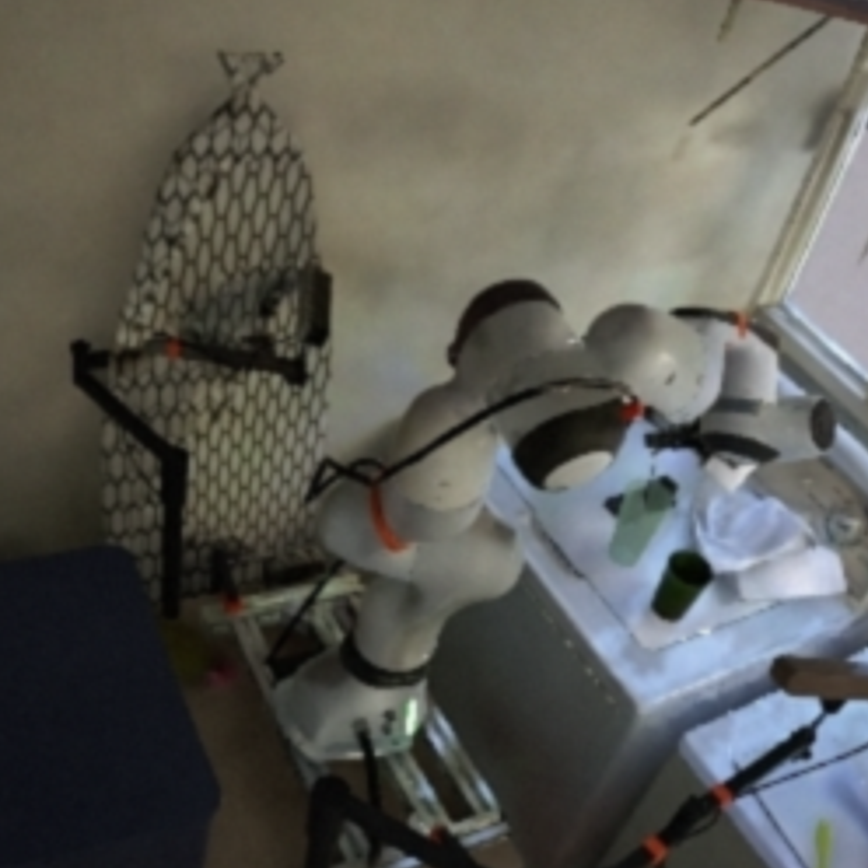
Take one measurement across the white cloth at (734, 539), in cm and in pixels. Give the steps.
Real size ~ 22.2 cm
Endpoints: (689, 539), (814, 539)
Size in pixels = 814 - 689 = 125 px
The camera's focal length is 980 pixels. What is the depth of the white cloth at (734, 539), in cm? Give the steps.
Distance from the camera = focal length * real size / size in pixels = 980 * 22.2 / 125 = 174.0 cm
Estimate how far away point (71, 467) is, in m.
1.453
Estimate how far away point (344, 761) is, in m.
1.332
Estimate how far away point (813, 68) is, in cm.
179.6
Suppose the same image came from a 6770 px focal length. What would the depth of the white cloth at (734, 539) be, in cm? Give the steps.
Distance from the camera = focal length * real size / size in pixels = 6770 * 22.2 / 125 = 1202.4 cm
